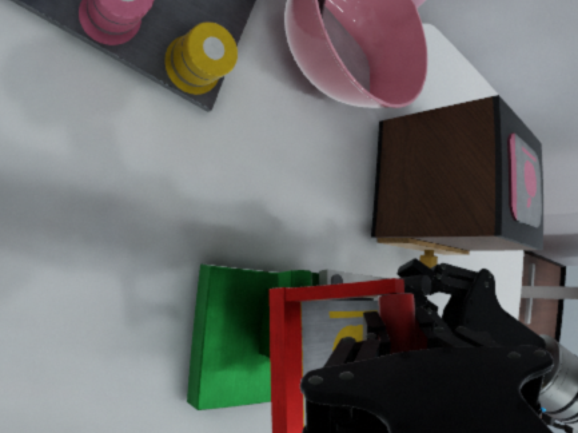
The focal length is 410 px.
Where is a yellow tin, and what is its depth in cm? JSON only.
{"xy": [212, 60], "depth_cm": 24.9}
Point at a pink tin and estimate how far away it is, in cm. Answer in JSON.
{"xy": [106, 0], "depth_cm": 20.3}
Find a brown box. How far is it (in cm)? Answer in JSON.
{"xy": [451, 158], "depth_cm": 33.9}
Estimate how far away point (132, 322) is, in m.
0.23
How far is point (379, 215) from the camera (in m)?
0.39
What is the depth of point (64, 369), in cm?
19.7
